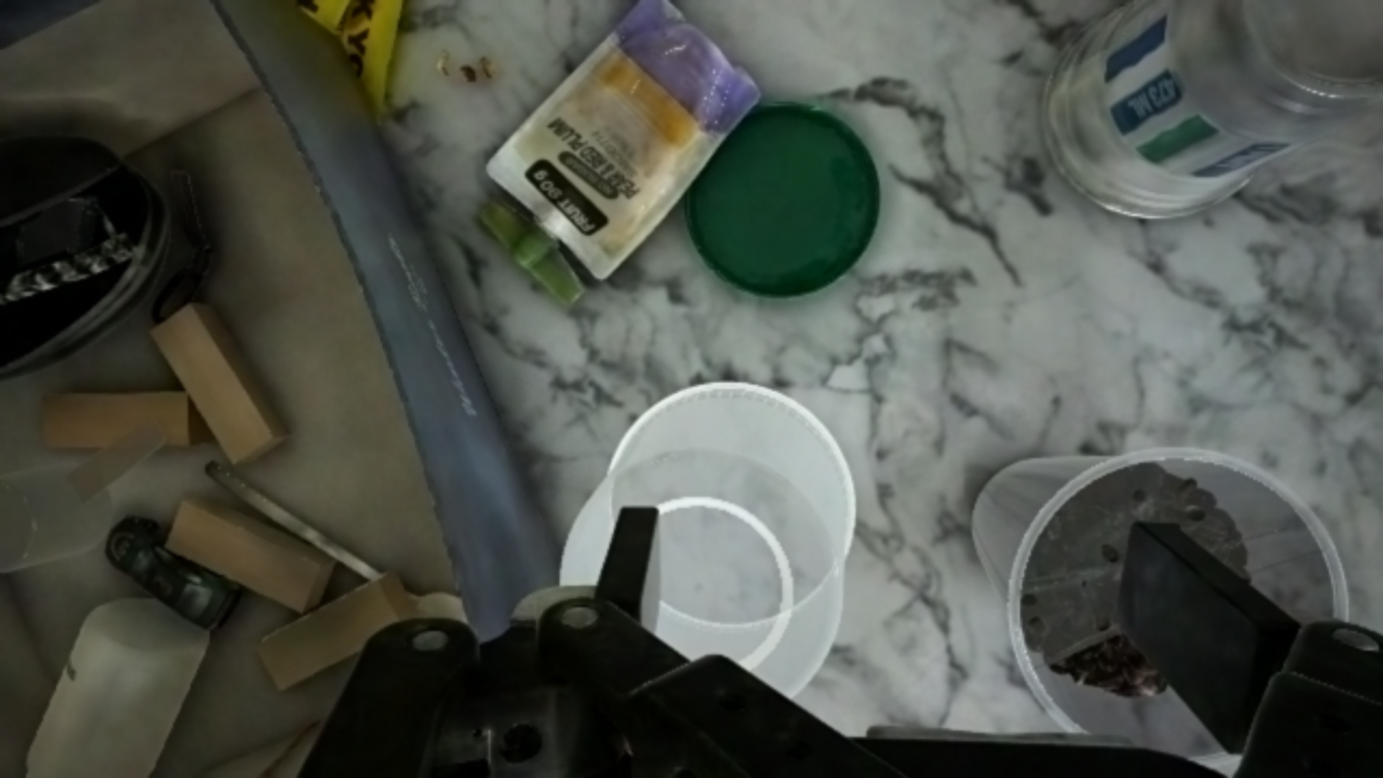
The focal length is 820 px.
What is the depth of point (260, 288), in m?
0.40
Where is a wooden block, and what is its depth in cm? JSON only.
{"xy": [286, 569], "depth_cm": 38.7}
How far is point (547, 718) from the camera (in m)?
0.10
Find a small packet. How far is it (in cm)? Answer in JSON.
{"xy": [588, 156], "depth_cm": 36.2}
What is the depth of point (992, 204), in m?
0.37
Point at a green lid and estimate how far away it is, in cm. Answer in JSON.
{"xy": [781, 193], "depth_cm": 37.2}
